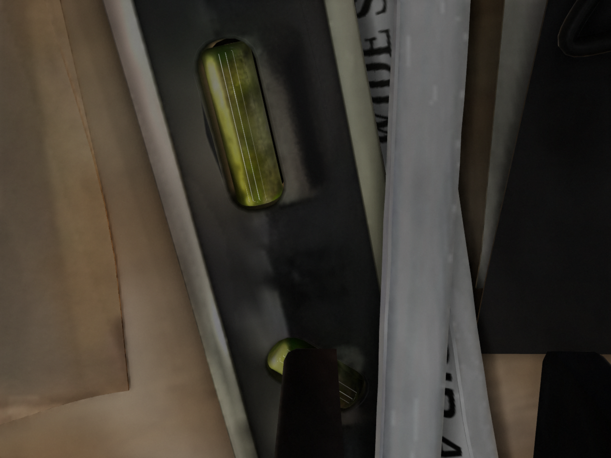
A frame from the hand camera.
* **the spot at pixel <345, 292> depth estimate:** 5.1 inches
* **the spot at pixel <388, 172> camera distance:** 4.5 inches
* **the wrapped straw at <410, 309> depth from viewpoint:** 4.5 inches
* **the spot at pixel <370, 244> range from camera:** 4.9 inches
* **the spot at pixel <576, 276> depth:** 5.3 inches
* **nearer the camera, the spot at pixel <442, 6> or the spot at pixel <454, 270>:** the spot at pixel <442, 6>
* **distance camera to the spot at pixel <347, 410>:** 5.4 inches
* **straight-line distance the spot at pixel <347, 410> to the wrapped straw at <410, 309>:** 1.3 inches
